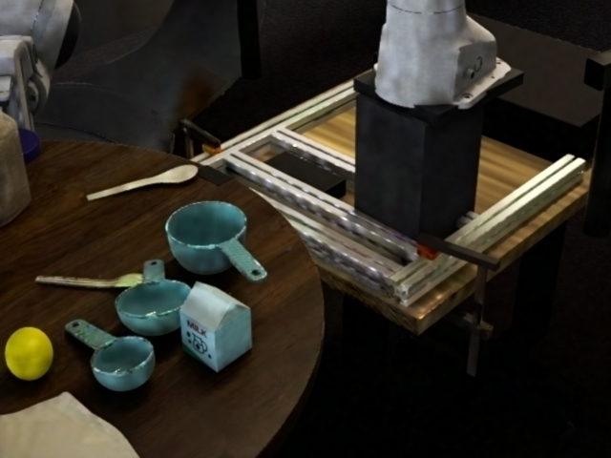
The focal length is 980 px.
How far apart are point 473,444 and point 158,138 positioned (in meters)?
1.17

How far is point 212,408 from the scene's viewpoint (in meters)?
0.95

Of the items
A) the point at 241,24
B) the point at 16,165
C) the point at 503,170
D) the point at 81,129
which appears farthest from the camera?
the point at 81,129

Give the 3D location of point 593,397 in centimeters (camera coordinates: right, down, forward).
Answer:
(72.8, 42.6, 247.8)

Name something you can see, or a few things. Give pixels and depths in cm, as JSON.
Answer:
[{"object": "yellow lemon", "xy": [34, 350], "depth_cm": 96.4}, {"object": "milk carton", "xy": [223, 329], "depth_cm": 97.1}, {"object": "small teal measuring cup", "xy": [120, 353], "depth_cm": 99.6}, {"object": "wooden spoon", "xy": [187, 172], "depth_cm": 130.8}, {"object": "fork", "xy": [125, 279], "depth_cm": 110.2}, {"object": "flat black block", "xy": [334, 189], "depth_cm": 168.8}]

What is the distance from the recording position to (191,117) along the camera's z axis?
2.84 m

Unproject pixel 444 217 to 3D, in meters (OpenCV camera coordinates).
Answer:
(0.221, -0.019, 1.557)

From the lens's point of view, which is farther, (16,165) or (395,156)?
(395,156)

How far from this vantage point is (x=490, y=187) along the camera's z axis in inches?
68.32

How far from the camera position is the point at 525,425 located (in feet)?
7.87

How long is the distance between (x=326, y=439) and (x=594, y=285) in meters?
1.00

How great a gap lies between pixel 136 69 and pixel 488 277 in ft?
5.76

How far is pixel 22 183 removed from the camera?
1.23 metres

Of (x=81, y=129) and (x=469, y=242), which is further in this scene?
(x=81, y=129)

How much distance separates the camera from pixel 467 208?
1.60 metres

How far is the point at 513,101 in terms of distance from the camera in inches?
71.34

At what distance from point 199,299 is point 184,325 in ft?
0.11

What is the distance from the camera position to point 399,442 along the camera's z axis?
221.0cm
